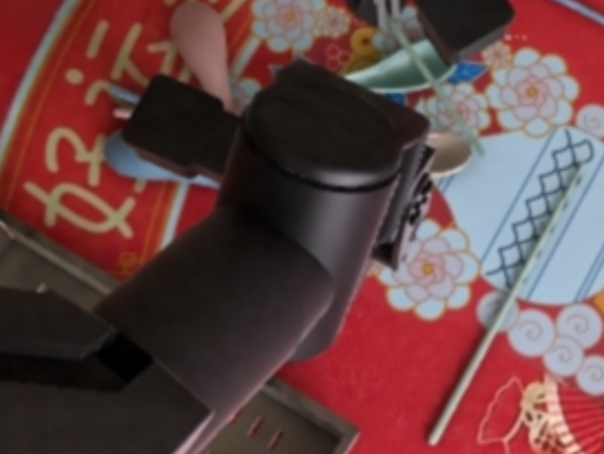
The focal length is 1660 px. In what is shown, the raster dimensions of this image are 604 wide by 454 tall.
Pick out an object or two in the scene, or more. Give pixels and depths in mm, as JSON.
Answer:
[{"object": "pink spoon", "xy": [193, 45], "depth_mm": 1178}]

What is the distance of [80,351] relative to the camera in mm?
599

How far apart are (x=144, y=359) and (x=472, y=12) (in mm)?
409

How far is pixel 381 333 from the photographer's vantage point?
1.134 m

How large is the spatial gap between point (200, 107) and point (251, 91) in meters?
0.248

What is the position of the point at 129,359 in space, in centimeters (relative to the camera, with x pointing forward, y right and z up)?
(61.7, -6.4, -4.9)

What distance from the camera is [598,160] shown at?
45.86 inches

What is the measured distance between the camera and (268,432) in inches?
43.88

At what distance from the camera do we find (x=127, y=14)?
120.8 centimetres

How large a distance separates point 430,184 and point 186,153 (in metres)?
0.150

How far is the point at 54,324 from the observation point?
1.964 feet

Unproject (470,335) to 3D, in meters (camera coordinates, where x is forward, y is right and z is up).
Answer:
(1.131, 0.115, -0.074)

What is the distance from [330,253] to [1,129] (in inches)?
19.16

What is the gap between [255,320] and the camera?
711mm

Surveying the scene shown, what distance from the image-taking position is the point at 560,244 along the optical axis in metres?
1.148
